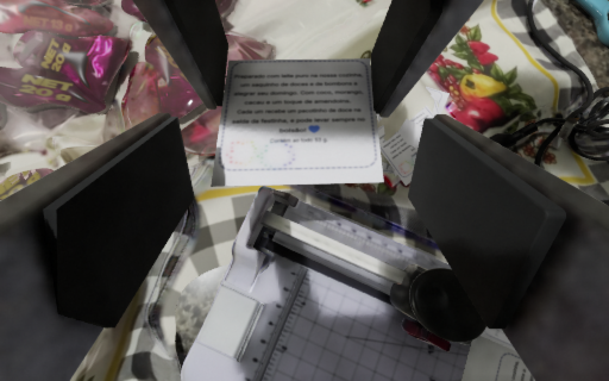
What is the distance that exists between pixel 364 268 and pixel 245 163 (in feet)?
0.303

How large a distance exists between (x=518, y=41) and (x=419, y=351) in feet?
1.033

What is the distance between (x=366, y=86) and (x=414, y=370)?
6.09 inches

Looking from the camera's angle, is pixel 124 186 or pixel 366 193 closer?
pixel 124 186

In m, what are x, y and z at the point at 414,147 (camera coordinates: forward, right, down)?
(0.258, 0.097, -0.038)

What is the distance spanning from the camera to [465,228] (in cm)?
6.6

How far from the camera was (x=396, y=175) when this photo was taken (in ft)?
0.841

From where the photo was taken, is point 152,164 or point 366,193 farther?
point 366,193

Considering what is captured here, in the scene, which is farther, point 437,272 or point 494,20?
point 494,20

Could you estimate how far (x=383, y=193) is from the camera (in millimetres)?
250

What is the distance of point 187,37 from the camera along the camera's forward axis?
0.261 ft

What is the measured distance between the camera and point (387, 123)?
0.856 ft

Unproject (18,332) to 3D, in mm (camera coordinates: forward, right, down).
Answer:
(41, -40, 20)

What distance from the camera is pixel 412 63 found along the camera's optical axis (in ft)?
0.284

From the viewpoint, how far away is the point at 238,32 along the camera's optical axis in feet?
0.944

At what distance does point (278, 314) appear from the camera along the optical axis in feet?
0.553

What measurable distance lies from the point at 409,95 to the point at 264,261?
19.7 centimetres
